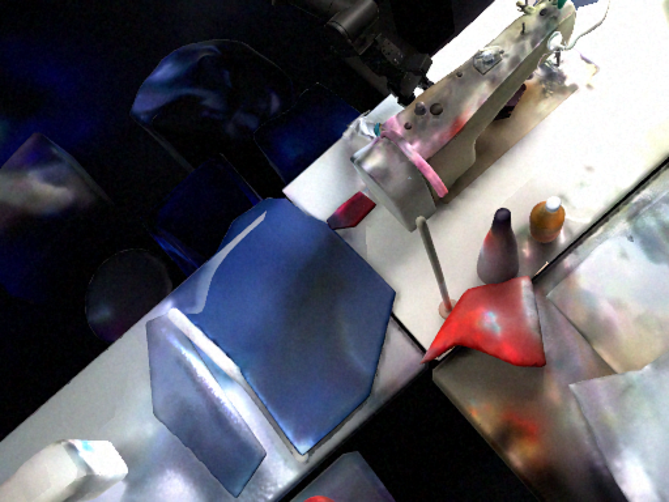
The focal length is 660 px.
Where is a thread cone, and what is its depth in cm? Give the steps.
Position in the image: (506, 256)
Opposite edges: (480, 247), (517, 244)
Apparent size = sqrt((517 - 480)^2 + (247 - 244)^2) = 37 px
Real size ≈ 7.8 cm
Depth = focal length * real size / apparent size = 660 * 7.8 / 37 = 139.1 cm
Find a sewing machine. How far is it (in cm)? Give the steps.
Position in the image: (478, 94)
Opposite edges: (376, 197), (573, 27)
Apparent size = sqrt((573 - 376)^2 + (197 - 27)^2) = 260 px
Real size ≈ 60.0 cm
Depth = focal length * real size / apparent size = 660 * 60.0 / 260 = 152.3 cm
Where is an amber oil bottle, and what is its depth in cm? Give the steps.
Position in the image: (549, 222)
Opposite edges: (529, 218), (561, 226)
Apparent size = sqrt((561 - 529)^2 + (226 - 218)^2) = 33 px
Real size ≈ 7.1 cm
Depth = focal length * real size / apparent size = 660 * 7.1 / 33 = 142.0 cm
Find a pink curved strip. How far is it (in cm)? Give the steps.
Position in the image: (409, 153)
Opposite edges: (384, 130), (447, 192)
Apparent size = sqrt((447 - 384)^2 + (192 - 130)^2) = 88 px
Real size ≈ 20.0 cm
Depth = focal length * real size / apparent size = 660 * 20.0 / 88 = 150.0 cm
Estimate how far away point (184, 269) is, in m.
1.96
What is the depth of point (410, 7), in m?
2.17
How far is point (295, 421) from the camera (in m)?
1.59
